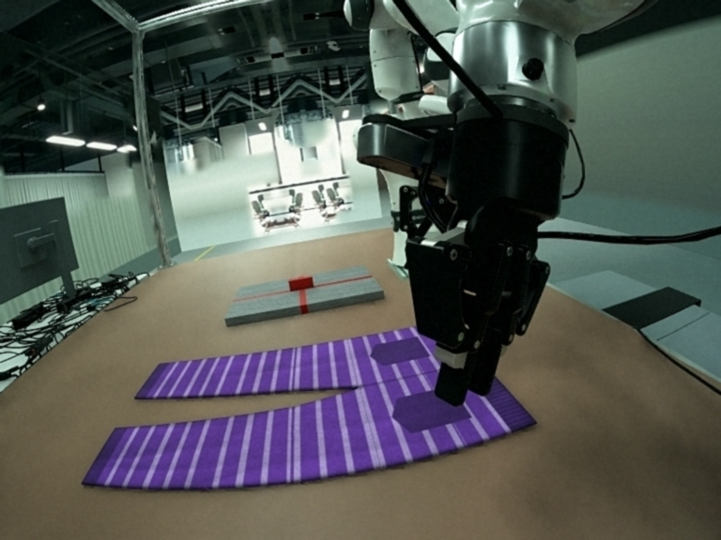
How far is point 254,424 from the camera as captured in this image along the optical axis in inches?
15.16

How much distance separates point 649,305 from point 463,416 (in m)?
0.899

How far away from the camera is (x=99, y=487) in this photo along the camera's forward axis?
0.891 ft

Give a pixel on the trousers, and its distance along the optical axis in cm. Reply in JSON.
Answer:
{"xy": [167, 457], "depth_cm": 32.6}

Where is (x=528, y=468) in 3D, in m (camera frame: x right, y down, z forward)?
(0.155, 0.183, 0.269)

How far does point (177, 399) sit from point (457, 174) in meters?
0.479

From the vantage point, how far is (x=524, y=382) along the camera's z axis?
398 mm

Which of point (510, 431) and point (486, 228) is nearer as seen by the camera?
point (486, 228)

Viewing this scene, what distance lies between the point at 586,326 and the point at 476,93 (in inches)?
19.19

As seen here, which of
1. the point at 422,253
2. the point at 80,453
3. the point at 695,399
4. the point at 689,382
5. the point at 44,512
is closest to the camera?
the point at 422,253

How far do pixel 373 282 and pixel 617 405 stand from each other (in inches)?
22.49

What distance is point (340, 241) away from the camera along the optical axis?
144.6 centimetres

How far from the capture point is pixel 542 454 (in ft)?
0.920

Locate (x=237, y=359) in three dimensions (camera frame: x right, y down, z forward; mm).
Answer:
(-203, 148, 551)

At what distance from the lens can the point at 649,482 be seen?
0.202 m

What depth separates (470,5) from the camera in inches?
7.16

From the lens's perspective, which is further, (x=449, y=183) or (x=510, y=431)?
(x=510, y=431)

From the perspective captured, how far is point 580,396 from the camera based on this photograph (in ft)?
1.131
